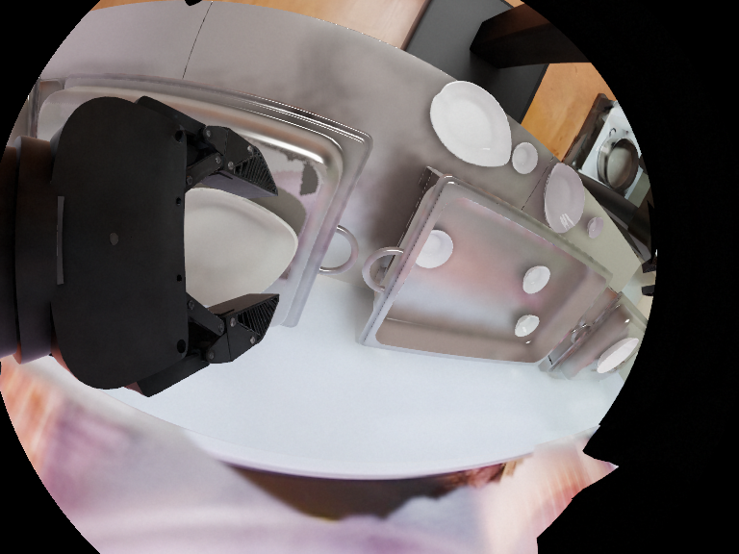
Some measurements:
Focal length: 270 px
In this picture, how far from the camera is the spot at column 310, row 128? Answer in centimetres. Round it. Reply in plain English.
About 26 centimeters.
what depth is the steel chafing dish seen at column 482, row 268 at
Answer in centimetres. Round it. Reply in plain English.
It's 48 centimeters away.
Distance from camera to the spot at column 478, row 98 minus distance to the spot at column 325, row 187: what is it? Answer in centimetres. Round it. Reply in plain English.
The gap is 15 centimeters.
